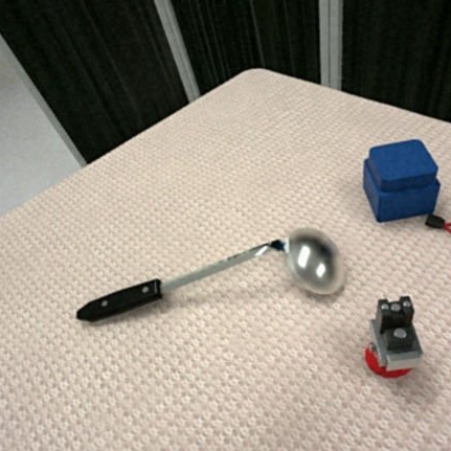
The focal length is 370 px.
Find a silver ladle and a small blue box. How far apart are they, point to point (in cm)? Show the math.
Silver ladle: pixel (305, 253), depth ~ 32.0 cm
Small blue box: pixel (398, 183), depth ~ 33.9 cm
Gap in the image plane ~ 10.9 cm
Depth gap = 33.9 - 32.0 = 1.9 cm
Straight-line distance = sqrt(gap in the image plane**2 + depth gap**2) = sqrt(10.9**2 + 1.9**2) = 11.1 cm
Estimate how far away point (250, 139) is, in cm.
50.2
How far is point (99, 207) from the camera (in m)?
0.45
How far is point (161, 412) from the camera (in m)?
0.28
